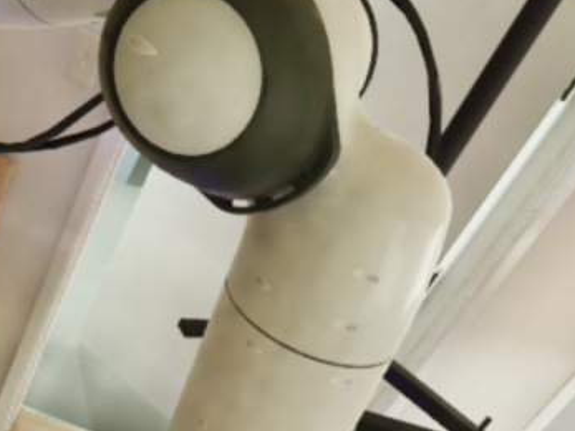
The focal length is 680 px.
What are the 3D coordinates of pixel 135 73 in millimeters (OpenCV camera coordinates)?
(-64, -60, 284)

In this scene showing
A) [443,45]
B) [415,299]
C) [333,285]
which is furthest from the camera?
[443,45]

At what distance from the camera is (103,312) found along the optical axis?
2.296 meters

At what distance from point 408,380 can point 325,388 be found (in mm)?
611

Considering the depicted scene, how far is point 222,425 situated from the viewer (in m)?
0.388

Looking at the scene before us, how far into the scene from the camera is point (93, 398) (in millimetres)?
2181

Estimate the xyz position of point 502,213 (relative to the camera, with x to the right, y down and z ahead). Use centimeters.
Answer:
(50.0, -0.3, 168.8)

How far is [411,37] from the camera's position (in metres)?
1.752

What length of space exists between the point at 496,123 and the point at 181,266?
39.40 inches

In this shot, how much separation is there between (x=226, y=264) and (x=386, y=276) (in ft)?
5.701

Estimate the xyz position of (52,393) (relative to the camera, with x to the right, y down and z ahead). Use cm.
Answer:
(-76.6, 58.1, 210.4)

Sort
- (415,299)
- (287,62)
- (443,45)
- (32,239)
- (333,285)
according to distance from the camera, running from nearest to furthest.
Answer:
(287,62) → (333,285) → (415,299) → (32,239) → (443,45)

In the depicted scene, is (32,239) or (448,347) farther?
(448,347)

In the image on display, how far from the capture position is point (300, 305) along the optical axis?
0.354 metres

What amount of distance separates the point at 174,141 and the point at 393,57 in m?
1.559

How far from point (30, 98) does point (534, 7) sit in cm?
112.2

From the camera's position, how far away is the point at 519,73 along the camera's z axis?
1.674 m

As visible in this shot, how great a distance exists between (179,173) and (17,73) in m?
1.278

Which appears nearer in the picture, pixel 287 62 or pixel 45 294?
pixel 287 62

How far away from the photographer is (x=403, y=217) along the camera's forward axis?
0.342 m

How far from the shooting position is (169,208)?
211.4 centimetres

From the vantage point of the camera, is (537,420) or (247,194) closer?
(247,194)

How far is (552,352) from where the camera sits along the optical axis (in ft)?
5.755
